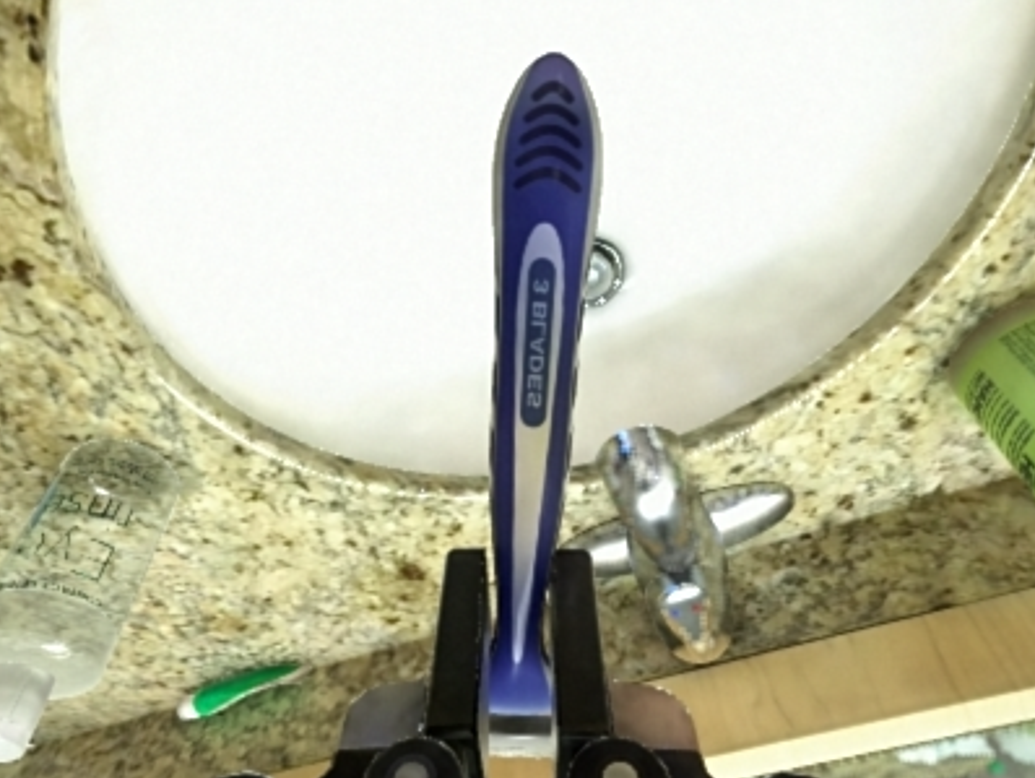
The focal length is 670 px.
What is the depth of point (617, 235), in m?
0.465
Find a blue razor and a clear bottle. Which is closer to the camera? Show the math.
Blue razor: at (547, 128), depth ≈ 9.9 cm
Clear bottle: at (87, 547), depth ≈ 31.4 cm
Compare the depths: 9.9 < 31.4
Answer: blue razor
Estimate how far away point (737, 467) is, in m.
0.414
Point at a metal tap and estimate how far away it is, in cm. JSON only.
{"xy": [672, 529], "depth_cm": 32.4}
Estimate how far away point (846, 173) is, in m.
0.394
